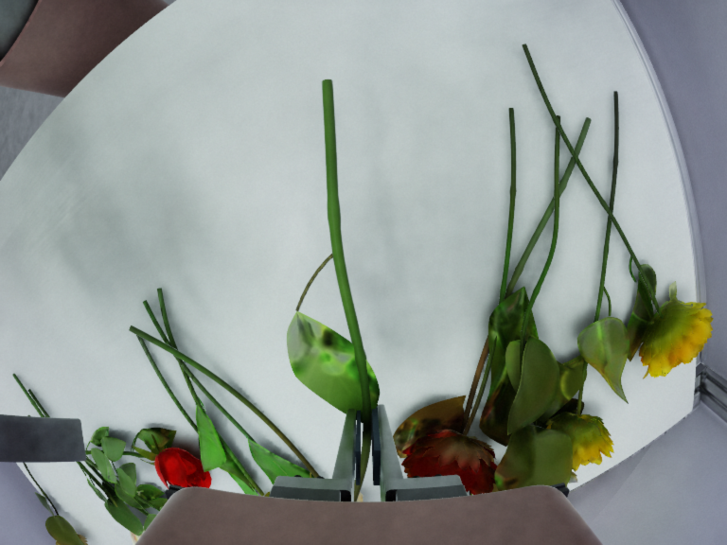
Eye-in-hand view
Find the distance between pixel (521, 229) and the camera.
24.6 centimeters
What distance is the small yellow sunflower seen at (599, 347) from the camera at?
24.4 centimeters
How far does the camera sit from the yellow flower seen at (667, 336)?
22.1 centimeters
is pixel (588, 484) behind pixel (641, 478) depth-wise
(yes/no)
Yes
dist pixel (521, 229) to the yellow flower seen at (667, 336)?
17.0 centimeters
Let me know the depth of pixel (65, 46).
20.2 centimeters
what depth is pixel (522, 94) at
22.3 centimeters
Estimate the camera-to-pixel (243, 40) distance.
22.0 centimeters
